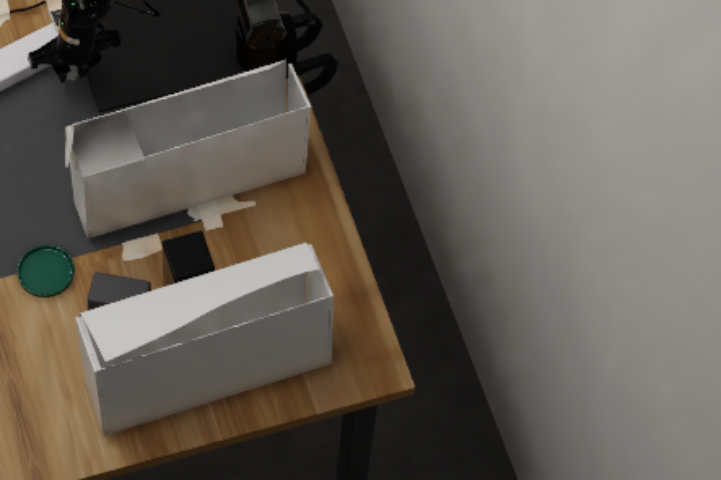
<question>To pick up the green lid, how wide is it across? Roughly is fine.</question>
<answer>0.1 meters</answer>
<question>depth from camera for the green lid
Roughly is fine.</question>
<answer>3.4 meters</answer>
